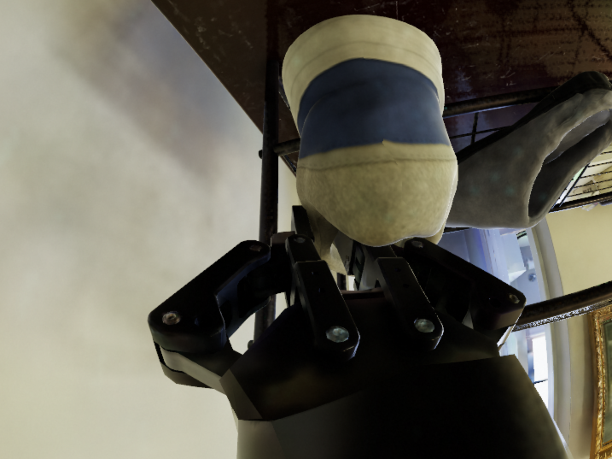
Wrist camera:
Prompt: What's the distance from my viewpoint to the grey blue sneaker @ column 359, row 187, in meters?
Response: around 0.111 meters

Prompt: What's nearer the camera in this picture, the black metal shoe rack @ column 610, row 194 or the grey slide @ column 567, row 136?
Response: the grey slide

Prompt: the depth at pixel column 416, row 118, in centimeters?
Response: around 11.4 centimeters

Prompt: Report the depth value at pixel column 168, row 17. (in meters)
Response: around 0.269 meters

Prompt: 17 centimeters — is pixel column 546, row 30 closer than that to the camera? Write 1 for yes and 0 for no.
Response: 0

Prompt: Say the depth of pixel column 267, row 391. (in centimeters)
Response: around 6.8 centimeters

